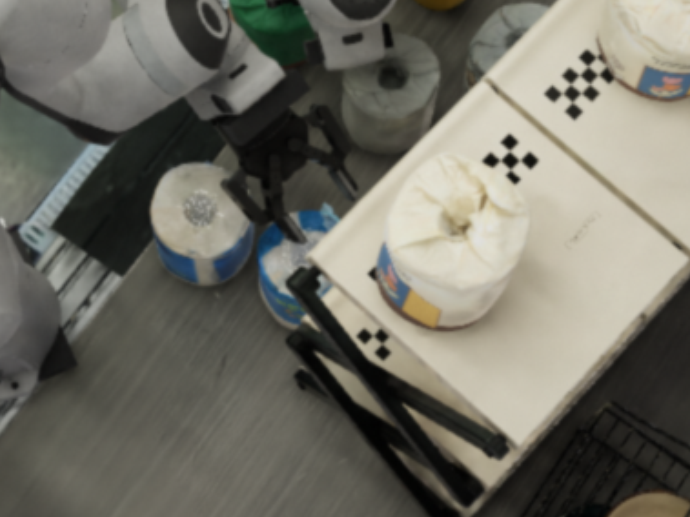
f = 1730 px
Estimate the camera's range to the spot at pixel <42, 110>.
A. 0.74 meters B. 2.28 meters C. 1.07 meters D. 1.56 meters
D

How far from the cream paper roll at pixel <679, 2> is the spot at pixel <468, 223>?
A. 0.27 meters B. 0.56 meters
A

Please report the distance between the lens and the cream paper roll at pixel <679, 2>.
A. 1.46 meters B. 0.34 meters C. 0.90 meters D. 0.55 meters
A

